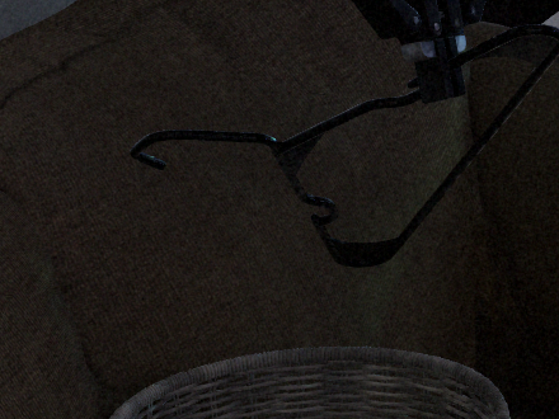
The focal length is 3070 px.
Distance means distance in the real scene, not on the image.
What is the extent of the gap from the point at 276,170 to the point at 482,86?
1.156ft

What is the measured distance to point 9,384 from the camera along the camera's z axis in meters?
2.059

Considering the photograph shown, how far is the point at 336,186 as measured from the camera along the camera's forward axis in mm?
2494

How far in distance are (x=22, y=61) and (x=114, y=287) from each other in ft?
0.709

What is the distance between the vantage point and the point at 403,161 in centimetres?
258.2

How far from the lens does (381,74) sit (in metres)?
2.597

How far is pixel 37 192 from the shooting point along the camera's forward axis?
227.4 centimetres

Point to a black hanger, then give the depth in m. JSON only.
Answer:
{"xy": [535, 37], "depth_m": 1.871}

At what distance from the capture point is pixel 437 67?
74.83 inches

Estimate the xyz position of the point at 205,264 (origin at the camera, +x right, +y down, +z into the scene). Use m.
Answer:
(-0.057, 0.042, 2.342)

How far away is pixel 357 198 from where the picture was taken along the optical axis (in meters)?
2.511

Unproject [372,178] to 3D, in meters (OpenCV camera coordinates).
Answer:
(0.077, -0.026, 2.539)

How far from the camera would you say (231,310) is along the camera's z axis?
2.348m
